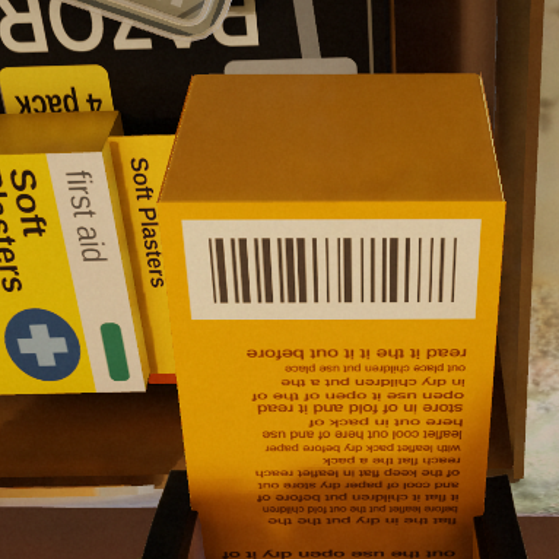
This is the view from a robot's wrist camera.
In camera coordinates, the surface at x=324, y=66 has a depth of 320 millimeters.
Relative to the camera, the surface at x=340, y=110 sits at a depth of 185 millimeters.
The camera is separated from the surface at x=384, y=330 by 173 millimeters.
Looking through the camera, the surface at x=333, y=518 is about 194 millimeters away.
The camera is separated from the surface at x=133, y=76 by 326 millimeters.
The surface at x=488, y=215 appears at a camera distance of 162 millimeters.
